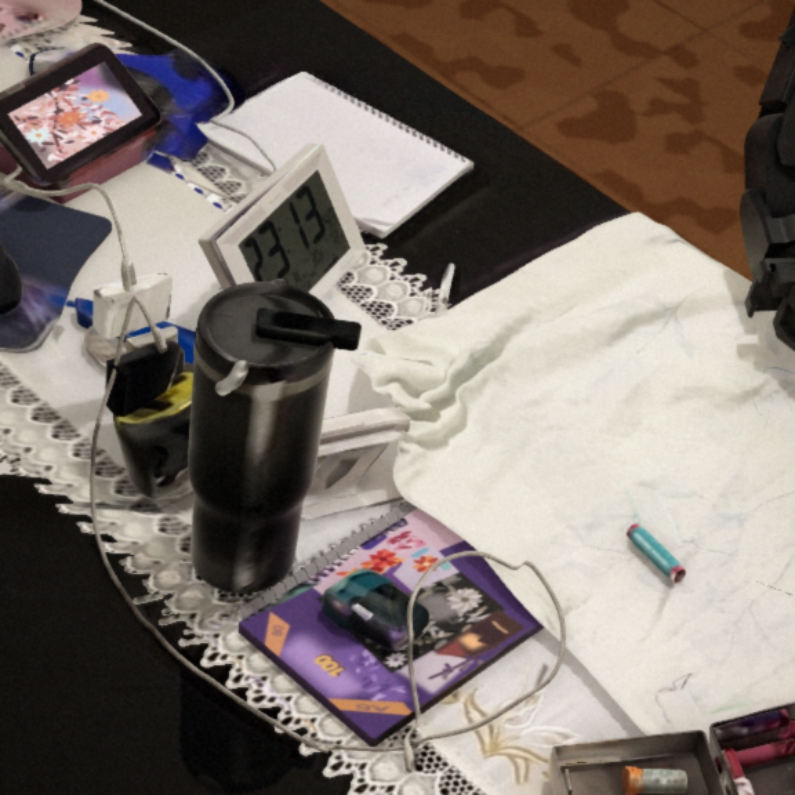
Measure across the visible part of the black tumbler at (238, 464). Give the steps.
True size ≈ 9.2 cm
Edges: (188, 456), (314, 476)
Size in the image = √((314 − 188)² + (476 − 456)²) = 128 px
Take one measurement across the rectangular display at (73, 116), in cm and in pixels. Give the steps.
True size ≈ 9.2 cm
Edges: (47, 67), (97, 158)
Size in the image = √((97 − 47)² + (158 − 67)²) = 104 px
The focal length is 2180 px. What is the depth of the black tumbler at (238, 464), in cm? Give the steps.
Distance = focal length × true size ÷ size in the image = 2180 × 9.2 ÷ 128 = 156.7 cm
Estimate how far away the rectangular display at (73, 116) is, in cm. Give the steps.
Distance = focal length × true size ÷ size in the image = 2180 × 9.2 ÷ 104 = 192.8 cm
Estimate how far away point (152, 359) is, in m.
1.663
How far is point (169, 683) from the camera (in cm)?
157.5
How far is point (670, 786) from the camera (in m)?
1.534
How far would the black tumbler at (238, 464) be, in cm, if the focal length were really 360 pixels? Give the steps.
Distance = focal length × true size ÷ size in the image = 360 × 9.2 ÷ 128 = 25.9 cm
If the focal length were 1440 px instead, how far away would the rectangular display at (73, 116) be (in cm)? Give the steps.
Distance = focal length × true size ÷ size in the image = 1440 × 9.2 ÷ 104 = 127.4 cm
